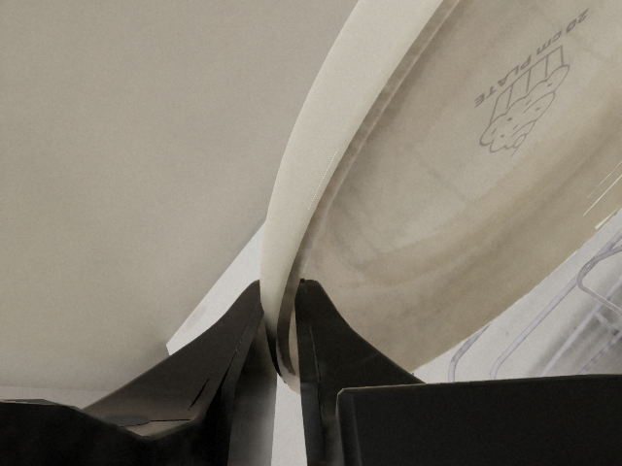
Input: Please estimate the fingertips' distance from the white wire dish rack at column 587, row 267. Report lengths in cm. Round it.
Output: Roughly 19 centimetres
